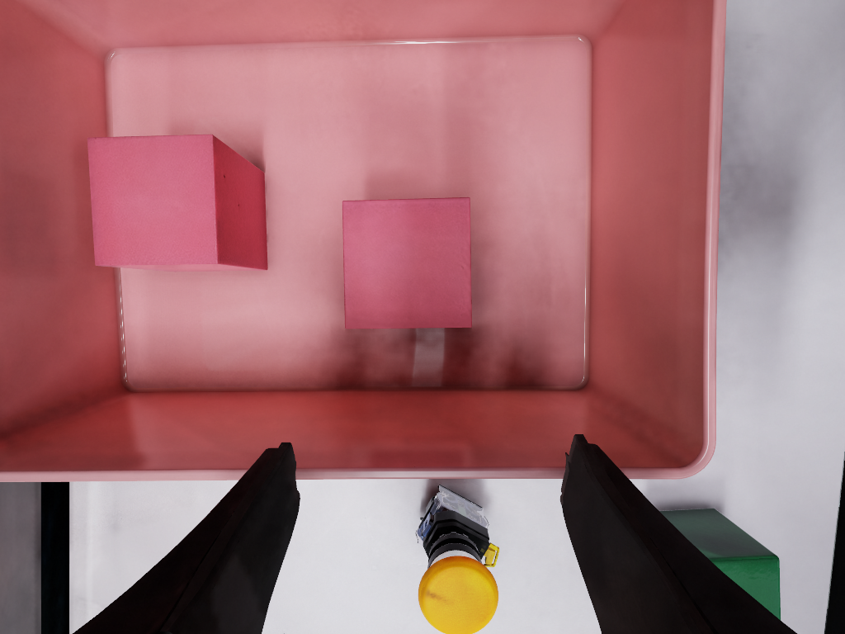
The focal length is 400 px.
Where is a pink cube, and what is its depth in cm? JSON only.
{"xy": [154, 213], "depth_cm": 18.7}
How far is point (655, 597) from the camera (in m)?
0.074
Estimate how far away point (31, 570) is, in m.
0.255
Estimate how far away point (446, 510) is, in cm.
23.6
